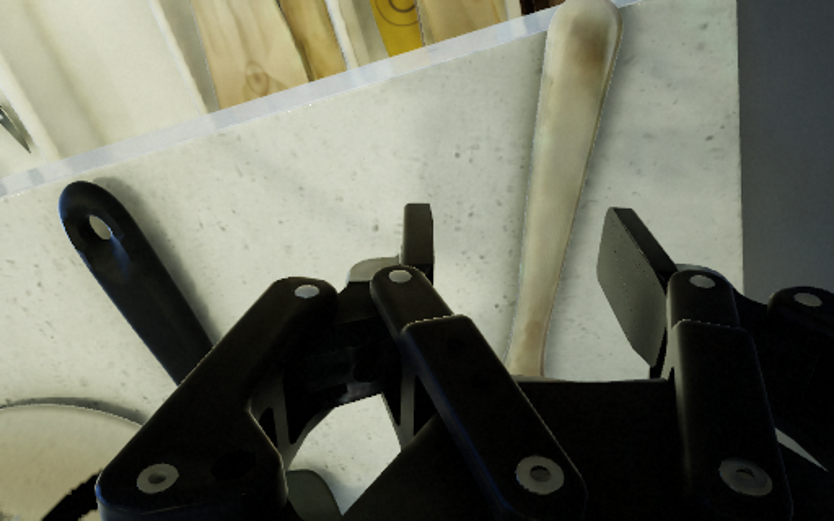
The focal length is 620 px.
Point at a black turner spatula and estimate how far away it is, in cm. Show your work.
Position in the image: (158, 319)
Edge pixels: (107, 295), (160, 259)
Size in pixels = sqrt((160 - 107)**2 + (295 - 259)**2) = 64 px
Physical size ~ 2.6 cm
Distance = focal length * physical size / size in pixels = 620 * 2.6 / 64 = 25.2 cm
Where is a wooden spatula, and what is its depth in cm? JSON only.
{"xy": [548, 209], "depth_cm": 26.9}
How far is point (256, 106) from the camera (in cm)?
27.2
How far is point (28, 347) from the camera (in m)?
0.302
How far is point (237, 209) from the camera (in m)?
0.273
